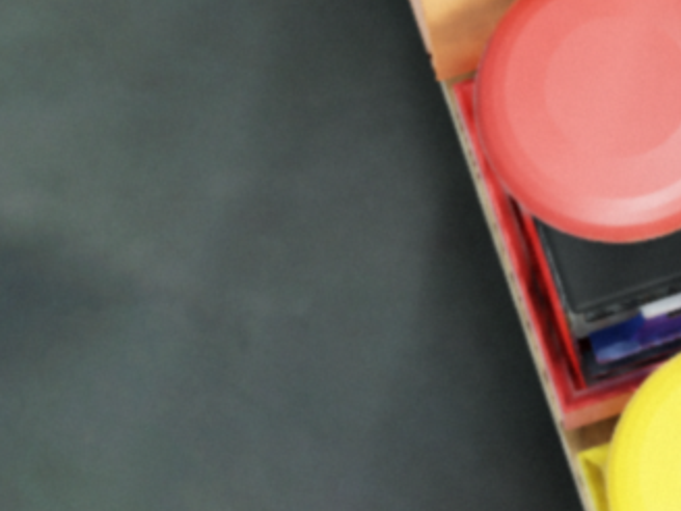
**Is the red push button @ (621, 154) at a shallower depth than the spot at pixel (192, 410)?**
Yes

**What is the distance between the camera and the spot at pixel (237, 343)? Answer in a sentence.**
From the look of it, the spot at pixel (237, 343) is 68.5 cm from the camera.

**Report the depth value at the spot at pixel (576, 397). Answer in a sentence.**
The camera sees the spot at pixel (576, 397) at a depth of 63.9 cm.

**How far into the scene is the spot at pixel (314, 368), counting from the camera? Answer in a sentence.**
In camera coordinates, the spot at pixel (314, 368) has a depth of 68.3 cm.

